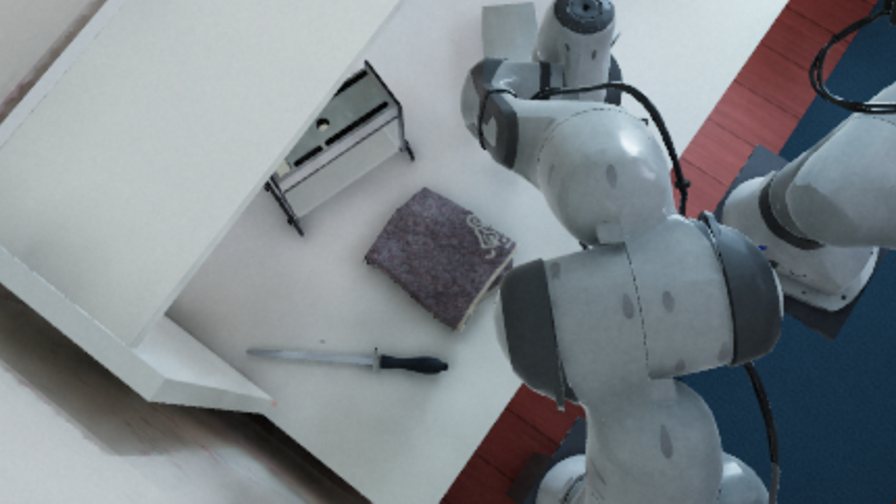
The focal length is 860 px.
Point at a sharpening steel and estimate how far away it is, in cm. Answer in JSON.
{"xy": [382, 361], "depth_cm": 126.1}
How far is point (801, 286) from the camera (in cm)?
124.9
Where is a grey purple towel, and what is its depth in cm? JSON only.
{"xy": [417, 248], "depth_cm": 128.0}
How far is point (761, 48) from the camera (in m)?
2.173
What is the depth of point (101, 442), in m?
0.781
